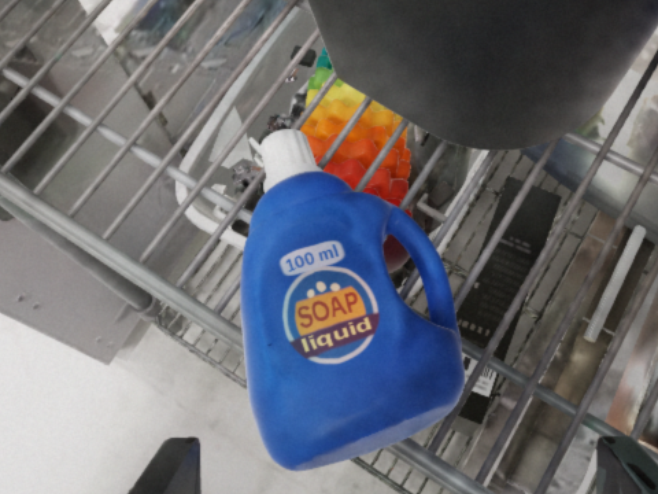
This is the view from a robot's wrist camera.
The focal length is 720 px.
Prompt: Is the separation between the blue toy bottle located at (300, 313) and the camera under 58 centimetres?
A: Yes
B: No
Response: A

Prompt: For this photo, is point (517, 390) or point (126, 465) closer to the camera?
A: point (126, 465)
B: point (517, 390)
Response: B

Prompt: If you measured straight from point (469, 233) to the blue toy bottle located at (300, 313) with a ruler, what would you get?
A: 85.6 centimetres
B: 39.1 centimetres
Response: A

